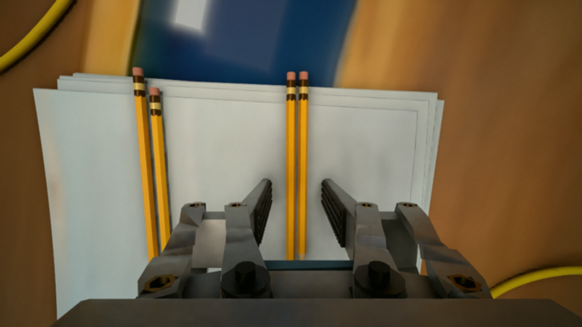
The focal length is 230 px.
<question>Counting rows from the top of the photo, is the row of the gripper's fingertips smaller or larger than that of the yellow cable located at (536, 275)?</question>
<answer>smaller</answer>
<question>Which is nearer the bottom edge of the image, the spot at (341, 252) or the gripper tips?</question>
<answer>the spot at (341, 252)</answer>
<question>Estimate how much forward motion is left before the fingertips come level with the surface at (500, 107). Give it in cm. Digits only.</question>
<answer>1.4</answer>
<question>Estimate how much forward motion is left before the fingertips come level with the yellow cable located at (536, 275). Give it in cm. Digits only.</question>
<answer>0.7</answer>
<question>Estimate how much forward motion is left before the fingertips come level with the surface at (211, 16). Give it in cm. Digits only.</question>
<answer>0.8</answer>
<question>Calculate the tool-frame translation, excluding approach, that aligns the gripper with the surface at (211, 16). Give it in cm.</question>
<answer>left 6.5 and up 13.6</answer>
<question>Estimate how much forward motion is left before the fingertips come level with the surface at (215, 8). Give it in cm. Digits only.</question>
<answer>0.8</answer>
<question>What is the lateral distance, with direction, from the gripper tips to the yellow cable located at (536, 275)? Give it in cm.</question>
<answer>right 21.3</answer>
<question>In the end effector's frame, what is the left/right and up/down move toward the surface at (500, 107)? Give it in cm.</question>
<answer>right 16.9 and up 6.9</answer>
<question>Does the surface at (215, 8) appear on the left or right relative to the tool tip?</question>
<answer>left</answer>
